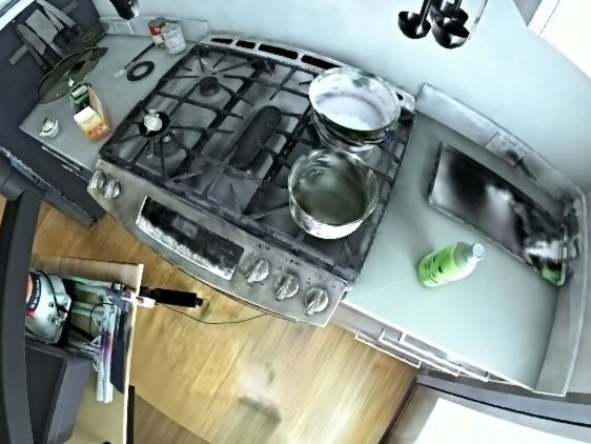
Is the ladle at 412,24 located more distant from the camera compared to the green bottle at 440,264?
Nope.
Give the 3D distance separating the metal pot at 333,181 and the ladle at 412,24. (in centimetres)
38 centimetres.
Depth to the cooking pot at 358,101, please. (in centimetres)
74 centimetres.
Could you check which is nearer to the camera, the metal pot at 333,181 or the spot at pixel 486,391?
The metal pot at 333,181.
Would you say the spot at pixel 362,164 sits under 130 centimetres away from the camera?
Yep.
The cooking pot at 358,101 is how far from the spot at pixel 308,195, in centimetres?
33 centimetres.
